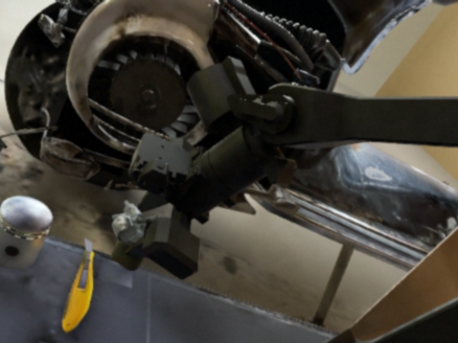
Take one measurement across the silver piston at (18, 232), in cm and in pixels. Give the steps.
Real size ≈ 8.4 cm
Opposite edges: (5, 267), (33, 197)
Size in the image = sqrt((33 - 5)^2 + (267 - 197)^2) = 75 px
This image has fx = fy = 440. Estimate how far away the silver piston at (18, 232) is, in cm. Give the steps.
Depth = focal length * real size / size in the image = 440 * 8.4 / 75 = 49.3 cm
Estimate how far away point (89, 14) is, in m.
0.63
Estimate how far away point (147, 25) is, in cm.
60.5
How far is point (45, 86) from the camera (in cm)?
86.9
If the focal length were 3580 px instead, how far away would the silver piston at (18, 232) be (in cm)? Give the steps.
Depth = focal length * real size / size in the image = 3580 * 8.4 / 75 = 401.0 cm
